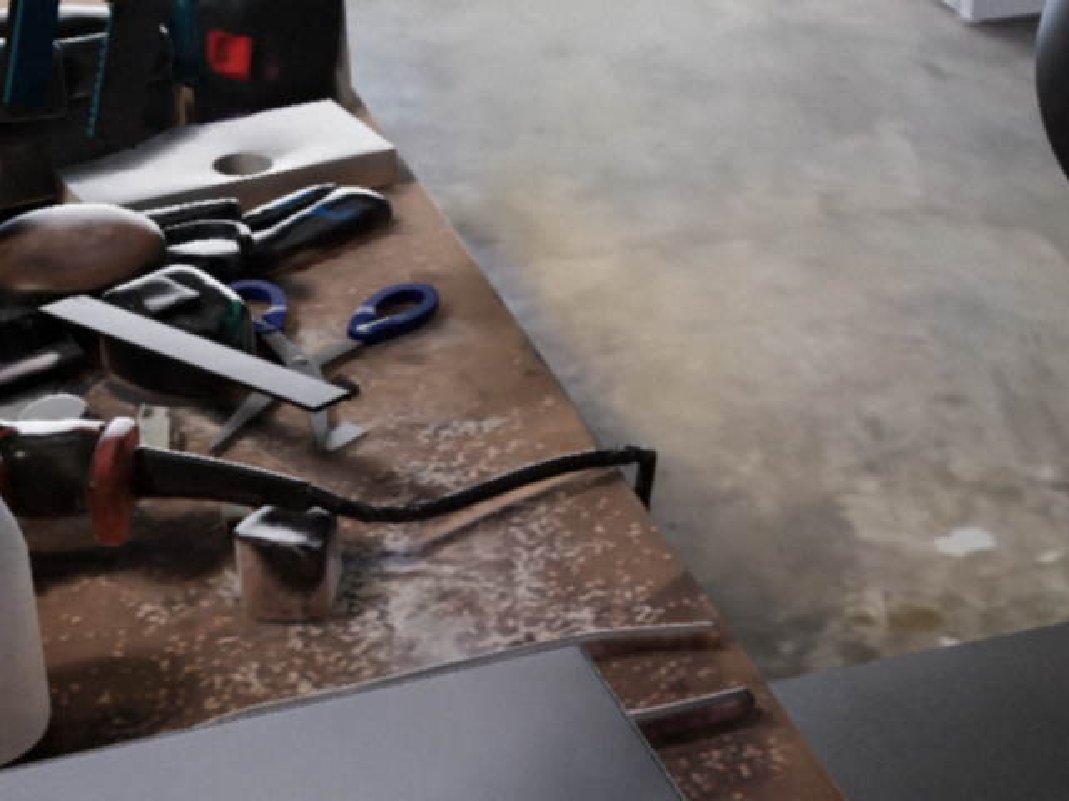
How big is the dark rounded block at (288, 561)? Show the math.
True span ≈ 3.9 cm
Opposite edges: (288, 510), (288, 620)
Apparent span = 620 - 510 = 110 px
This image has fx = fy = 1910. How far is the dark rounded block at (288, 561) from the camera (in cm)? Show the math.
Distance from the camera = focal length × true span / apparent span = 1910 × 3.9 / 110 = 67.7 cm
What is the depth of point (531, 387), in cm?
80.5
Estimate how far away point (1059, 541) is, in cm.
211.6
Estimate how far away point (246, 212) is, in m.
0.978
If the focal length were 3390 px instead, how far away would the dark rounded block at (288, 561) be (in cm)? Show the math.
Distance from the camera = focal length × true span / apparent span = 3390 × 3.9 / 110 = 120.2 cm
